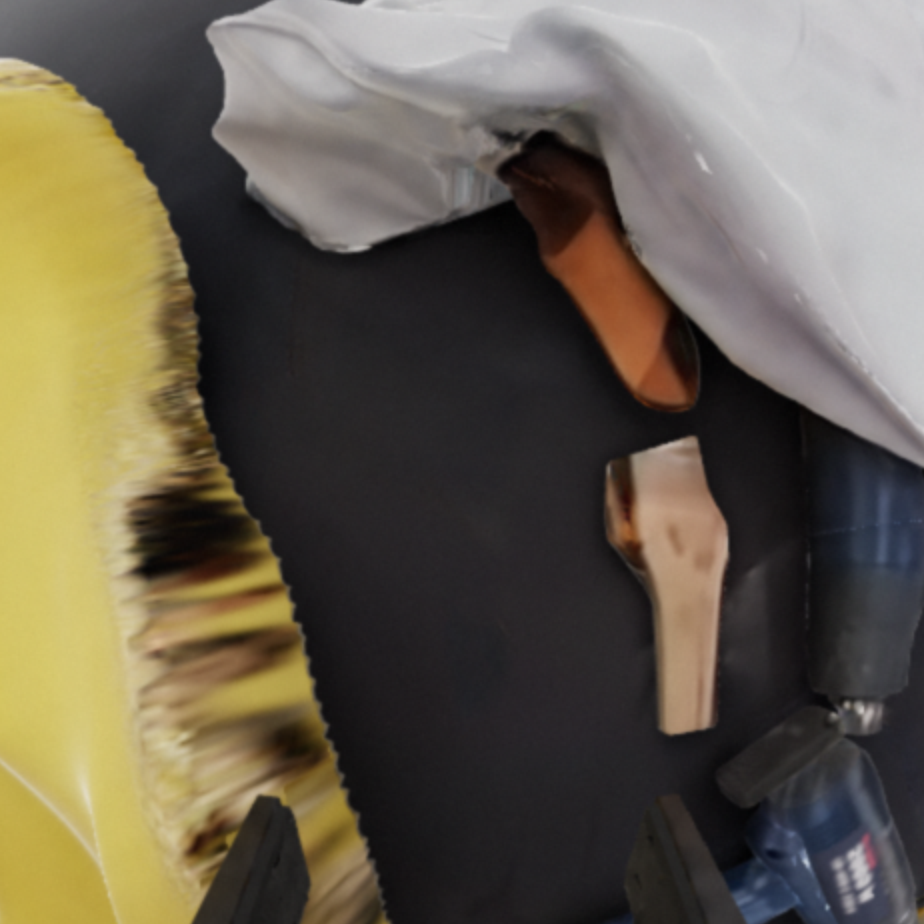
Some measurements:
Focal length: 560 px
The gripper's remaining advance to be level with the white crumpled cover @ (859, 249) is 0.191 m.
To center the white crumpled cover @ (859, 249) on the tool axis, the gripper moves 0.217 m right and 0.153 m up.
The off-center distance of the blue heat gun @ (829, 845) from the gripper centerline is 0.174 m right.
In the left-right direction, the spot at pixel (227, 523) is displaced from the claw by 0.094 m left.
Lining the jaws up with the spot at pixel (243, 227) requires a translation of 0.141 m left and 0.169 m up.
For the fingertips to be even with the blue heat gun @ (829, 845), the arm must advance 0.076 m.
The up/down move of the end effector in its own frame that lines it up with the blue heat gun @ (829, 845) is 0.130 m down.
